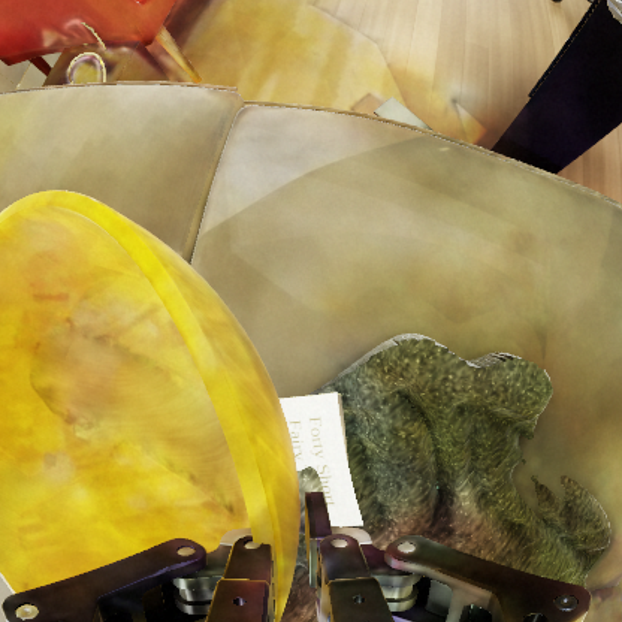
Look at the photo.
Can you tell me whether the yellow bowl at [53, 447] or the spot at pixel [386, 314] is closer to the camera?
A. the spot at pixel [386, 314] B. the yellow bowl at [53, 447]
B

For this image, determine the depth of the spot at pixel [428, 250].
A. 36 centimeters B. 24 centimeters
A

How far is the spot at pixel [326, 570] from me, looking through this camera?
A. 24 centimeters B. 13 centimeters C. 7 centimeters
C

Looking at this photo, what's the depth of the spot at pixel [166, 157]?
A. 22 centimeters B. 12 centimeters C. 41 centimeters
C

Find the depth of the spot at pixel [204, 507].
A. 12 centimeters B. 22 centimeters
B

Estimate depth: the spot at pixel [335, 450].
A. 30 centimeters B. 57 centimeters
A

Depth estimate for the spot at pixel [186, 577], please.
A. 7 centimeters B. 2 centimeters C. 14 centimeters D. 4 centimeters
A

